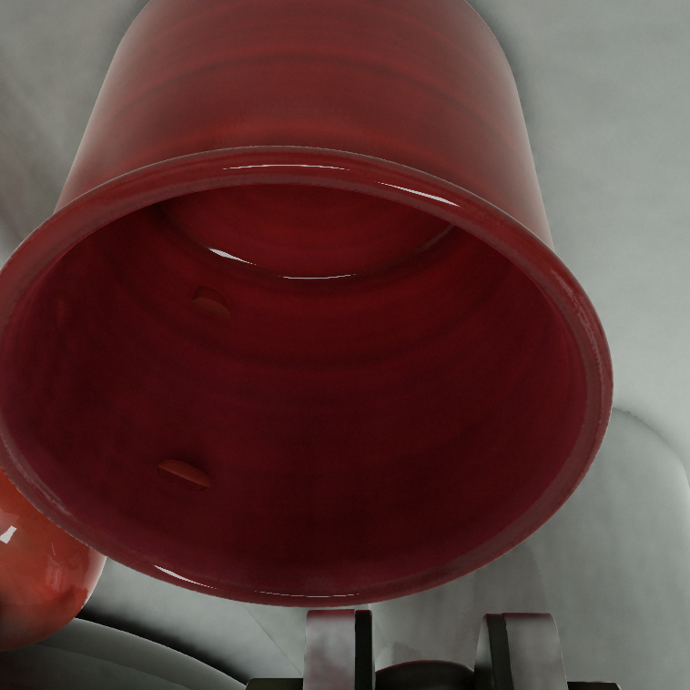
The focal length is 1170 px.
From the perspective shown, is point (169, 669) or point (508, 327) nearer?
point (508, 327)

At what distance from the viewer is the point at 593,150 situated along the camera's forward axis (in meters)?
0.230

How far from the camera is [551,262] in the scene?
148 mm

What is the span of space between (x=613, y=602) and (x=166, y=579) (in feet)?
0.302

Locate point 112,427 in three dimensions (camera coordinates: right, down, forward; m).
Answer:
(-0.039, 0.014, 0.200)

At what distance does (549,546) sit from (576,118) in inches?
3.43

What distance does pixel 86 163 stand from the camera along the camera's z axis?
0.553 ft

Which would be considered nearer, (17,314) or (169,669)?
(17,314)

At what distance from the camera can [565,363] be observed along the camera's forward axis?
0.172 meters

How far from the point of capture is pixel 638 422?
0.279 metres

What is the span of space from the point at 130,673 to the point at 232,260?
5.31 inches

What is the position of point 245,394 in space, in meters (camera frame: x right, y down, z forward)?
(-0.019, 0.009, 0.225)

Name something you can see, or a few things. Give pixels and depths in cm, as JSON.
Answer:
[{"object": "red cup", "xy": [265, 139], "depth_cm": 14.9}]

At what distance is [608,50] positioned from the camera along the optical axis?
0.707 feet

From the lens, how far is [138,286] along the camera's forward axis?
8.82 inches

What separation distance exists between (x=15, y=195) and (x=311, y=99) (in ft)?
0.292

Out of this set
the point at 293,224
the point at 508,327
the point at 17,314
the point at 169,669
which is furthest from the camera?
the point at 169,669

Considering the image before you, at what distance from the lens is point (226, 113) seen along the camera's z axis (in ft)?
0.509
